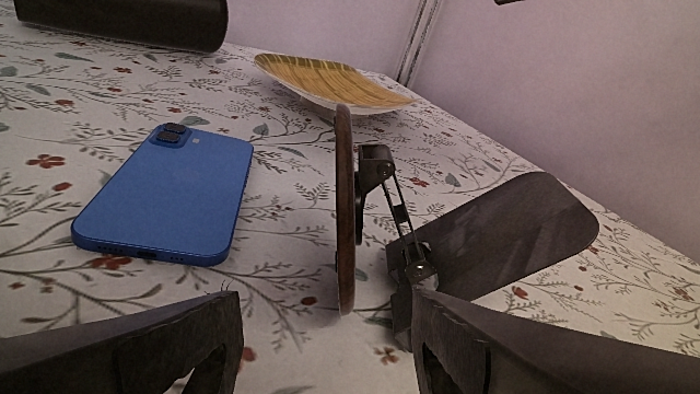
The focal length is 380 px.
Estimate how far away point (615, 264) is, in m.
0.335
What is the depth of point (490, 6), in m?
0.669
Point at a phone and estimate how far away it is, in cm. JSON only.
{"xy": [190, 178], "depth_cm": 23.8}
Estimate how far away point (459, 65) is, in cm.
72.8
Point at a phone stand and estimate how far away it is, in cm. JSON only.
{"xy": [544, 226], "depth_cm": 17.0}
